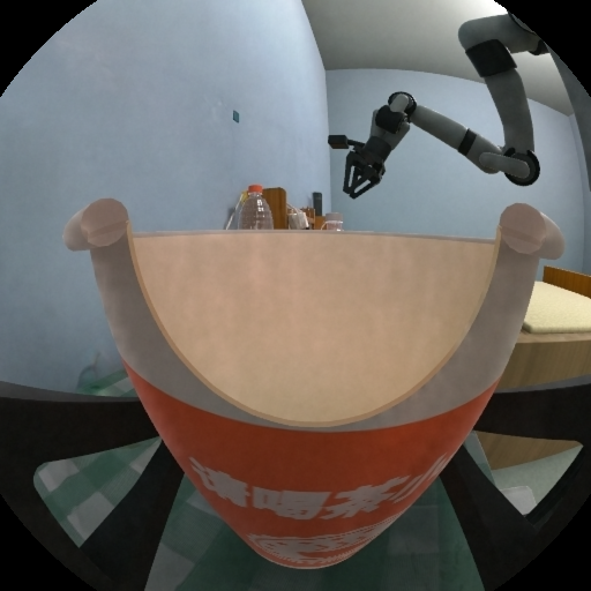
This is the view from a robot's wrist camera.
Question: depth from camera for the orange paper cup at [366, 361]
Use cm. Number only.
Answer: 9.1

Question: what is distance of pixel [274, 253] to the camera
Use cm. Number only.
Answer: 9.1

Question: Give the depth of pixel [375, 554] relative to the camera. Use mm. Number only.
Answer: 73

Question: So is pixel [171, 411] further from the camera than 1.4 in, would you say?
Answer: no

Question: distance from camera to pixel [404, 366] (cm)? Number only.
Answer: 7.9

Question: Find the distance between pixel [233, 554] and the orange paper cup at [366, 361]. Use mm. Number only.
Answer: 130

